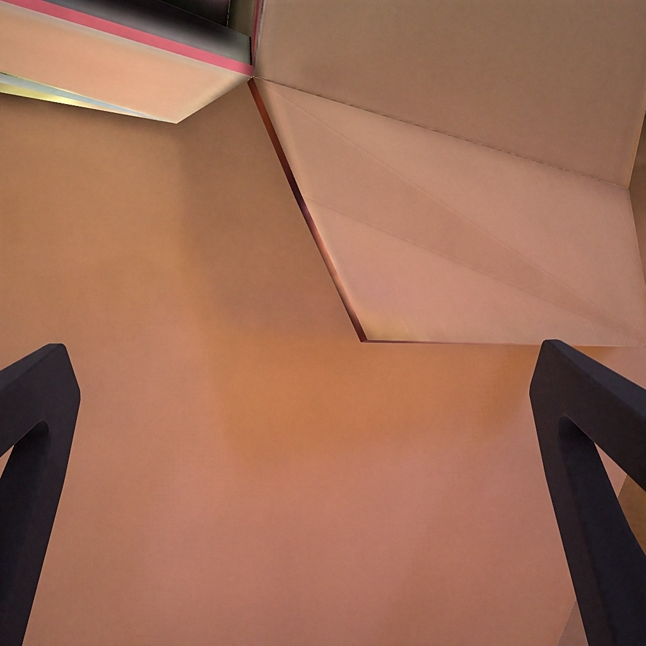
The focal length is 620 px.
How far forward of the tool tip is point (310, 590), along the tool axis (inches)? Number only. 3.0
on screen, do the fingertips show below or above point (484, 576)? above
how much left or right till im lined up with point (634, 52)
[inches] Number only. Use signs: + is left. -6.7
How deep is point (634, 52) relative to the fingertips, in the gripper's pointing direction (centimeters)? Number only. 25.1
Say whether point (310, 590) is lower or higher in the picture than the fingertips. lower
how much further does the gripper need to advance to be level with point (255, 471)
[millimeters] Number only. 99
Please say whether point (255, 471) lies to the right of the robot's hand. no
